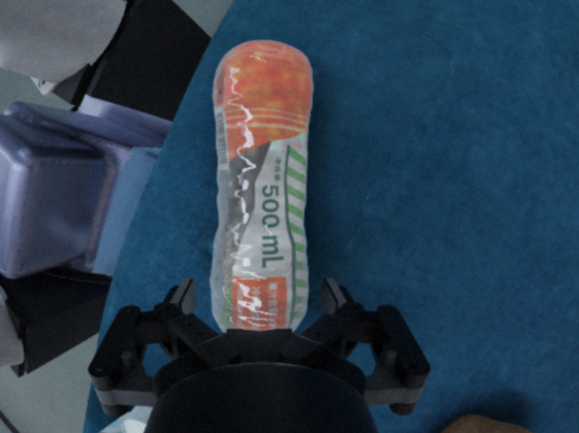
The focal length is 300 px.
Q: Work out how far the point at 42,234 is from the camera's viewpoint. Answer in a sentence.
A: The point at 42,234 sits 31.6 centimeters from the camera.
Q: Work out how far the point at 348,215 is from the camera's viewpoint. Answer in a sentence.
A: The point at 348,215 sits 21.7 centimeters from the camera.
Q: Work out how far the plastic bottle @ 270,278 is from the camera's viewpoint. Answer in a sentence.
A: The plastic bottle @ 270,278 sits 16.7 centimeters from the camera.
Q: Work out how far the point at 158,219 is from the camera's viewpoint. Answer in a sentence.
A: The point at 158,219 sits 24.3 centimeters from the camera.
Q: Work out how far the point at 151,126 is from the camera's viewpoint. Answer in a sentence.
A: The point at 151,126 sits 60.9 centimeters from the camera.
